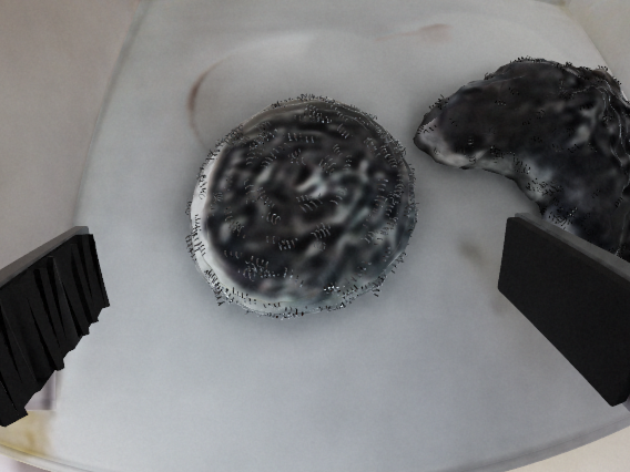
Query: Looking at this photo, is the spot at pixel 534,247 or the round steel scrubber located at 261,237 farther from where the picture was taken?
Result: The round steel scrubber located at 261,237.
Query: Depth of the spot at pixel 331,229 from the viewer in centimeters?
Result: 11.9 cm.
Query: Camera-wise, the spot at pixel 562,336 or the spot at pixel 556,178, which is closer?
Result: The spot at pixel 562,336.
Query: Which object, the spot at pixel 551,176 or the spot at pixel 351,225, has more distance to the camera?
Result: The spot at pixel 551,176.
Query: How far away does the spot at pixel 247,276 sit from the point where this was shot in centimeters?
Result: 11.7 cm.
